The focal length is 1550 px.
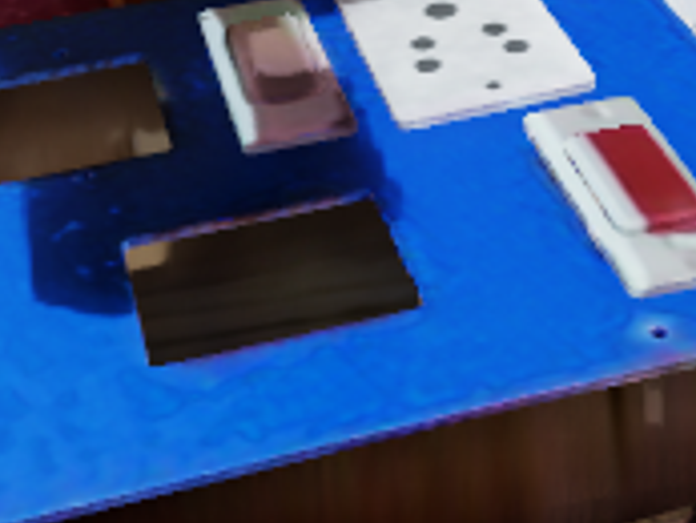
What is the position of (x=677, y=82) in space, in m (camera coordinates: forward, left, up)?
(0.313, -0.068, 0.037)

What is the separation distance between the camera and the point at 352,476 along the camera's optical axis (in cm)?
25.9

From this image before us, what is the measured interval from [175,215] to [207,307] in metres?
0.05

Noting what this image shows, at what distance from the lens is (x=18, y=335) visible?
0.27m

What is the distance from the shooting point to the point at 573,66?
31.4 centimetres

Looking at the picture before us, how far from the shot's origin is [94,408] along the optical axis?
24.9 cm

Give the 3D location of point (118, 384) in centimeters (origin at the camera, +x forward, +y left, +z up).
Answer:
(25.3, 3.6, -1.9)

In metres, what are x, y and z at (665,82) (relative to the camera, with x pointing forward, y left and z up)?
(0.313, -0.065, 0.037)

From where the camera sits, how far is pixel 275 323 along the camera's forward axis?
330mm

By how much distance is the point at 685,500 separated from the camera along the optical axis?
0.29m

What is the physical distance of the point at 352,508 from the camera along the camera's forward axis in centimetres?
26.4

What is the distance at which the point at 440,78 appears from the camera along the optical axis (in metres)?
0.32

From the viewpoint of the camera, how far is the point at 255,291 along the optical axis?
1.112 ft
